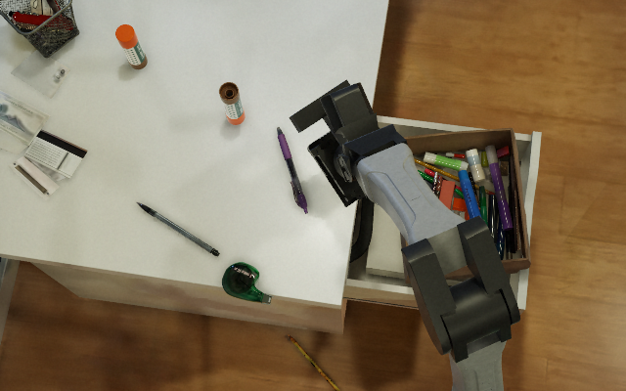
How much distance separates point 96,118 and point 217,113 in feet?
0.617

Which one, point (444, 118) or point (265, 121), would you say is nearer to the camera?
point (265, 121)

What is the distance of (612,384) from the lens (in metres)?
2.162

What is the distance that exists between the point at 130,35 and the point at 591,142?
3.990 feet

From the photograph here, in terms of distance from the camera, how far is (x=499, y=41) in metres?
2.391

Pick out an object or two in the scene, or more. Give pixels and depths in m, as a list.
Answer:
- paper voucher (22, 118): 1.580 m
- mechanical pencil (193, 238): 1.512 m
- card (65, 156): 1.560 m
- clear packet (37, 78): 1.599 m

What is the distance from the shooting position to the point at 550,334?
2195 mm

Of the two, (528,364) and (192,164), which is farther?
(528,364)

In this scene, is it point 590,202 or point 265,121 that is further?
point 590,202

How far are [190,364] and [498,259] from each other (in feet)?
4.189

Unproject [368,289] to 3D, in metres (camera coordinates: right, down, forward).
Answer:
(0.097, 0.165, 1.786)

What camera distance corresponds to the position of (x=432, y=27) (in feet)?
7.894

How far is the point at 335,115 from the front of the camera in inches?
50.95

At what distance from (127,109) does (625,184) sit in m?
1.215

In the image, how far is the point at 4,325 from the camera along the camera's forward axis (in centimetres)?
223.3

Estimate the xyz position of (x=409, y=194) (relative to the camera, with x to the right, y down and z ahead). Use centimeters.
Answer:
(10.6, -0.2, 112.2)

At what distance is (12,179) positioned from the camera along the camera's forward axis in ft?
5.105

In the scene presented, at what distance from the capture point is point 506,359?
2184mm
